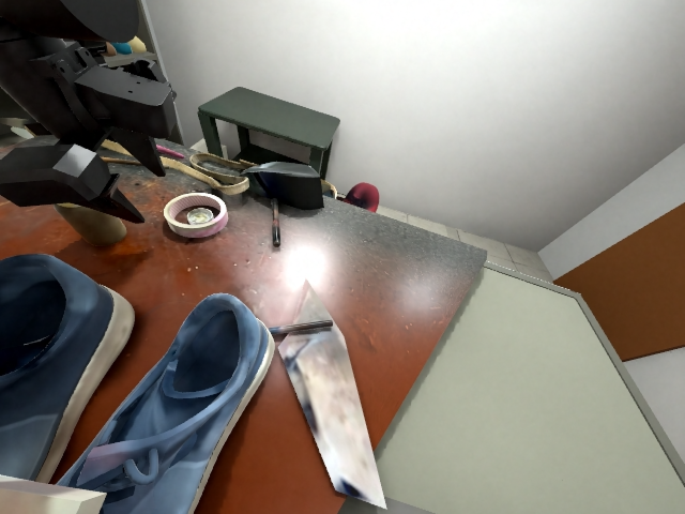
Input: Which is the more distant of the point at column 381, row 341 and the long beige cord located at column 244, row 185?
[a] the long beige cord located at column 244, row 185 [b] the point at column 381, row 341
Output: a
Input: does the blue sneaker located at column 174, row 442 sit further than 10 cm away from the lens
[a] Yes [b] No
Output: a
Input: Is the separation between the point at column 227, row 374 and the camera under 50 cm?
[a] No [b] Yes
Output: b
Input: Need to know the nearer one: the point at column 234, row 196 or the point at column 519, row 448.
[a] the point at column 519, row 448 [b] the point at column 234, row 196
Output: a
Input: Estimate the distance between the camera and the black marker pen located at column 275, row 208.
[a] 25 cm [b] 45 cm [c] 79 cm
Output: b
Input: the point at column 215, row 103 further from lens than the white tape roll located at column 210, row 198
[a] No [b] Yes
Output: b
